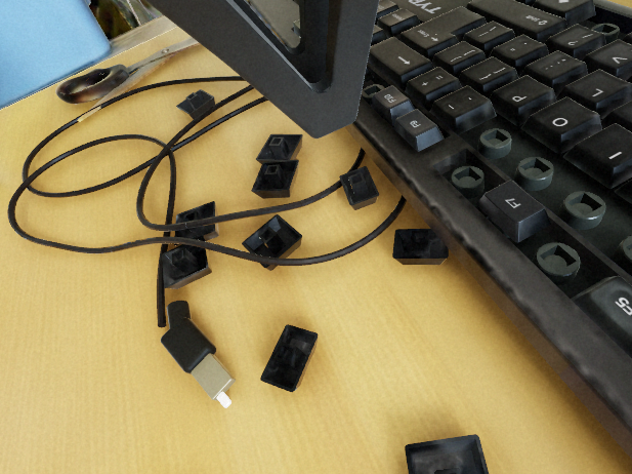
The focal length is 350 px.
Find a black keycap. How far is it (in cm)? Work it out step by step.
Location: (359, 181)
Edges: (345, 193), (373, 183)
Apparent size = √((373 − 345)² + (193 − 183)²) = 30 px
Physical size ≈ 1.2 cm
Distance = focal length × physical size ÷ apparent size = 350 × 1.2 ÷ 30 = 14.0 cm
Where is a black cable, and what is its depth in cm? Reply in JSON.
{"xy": [229, 216], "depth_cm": 13.5}
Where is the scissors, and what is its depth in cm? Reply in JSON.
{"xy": [72, 88], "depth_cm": 25.8}
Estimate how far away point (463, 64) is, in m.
0.142
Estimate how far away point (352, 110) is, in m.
0.101
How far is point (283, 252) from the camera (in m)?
0.127
